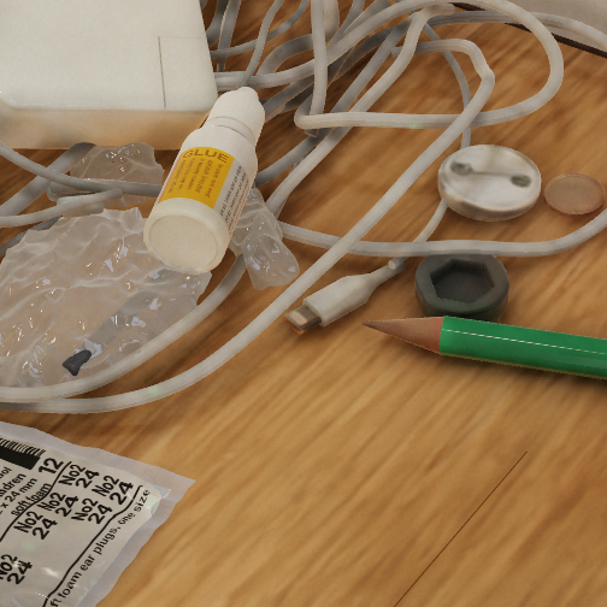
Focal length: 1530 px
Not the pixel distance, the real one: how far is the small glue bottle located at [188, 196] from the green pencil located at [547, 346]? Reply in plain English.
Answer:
It's about 10.6 cm.
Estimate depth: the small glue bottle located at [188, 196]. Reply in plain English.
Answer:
Roughly 42.0 cm.
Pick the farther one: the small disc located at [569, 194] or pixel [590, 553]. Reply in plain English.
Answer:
I think the small disc located at [569, 194].
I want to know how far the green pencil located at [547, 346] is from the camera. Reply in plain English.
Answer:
Maybe 41.3 cm.
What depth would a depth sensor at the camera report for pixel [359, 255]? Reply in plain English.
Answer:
Maybe 45.8 cm.
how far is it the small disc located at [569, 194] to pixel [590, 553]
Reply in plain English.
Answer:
They're about 13.3 cm apart.
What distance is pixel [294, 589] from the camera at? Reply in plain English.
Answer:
It's about 37.3 cm away.
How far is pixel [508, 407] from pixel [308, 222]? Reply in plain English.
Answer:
Just about 9.5 cm.
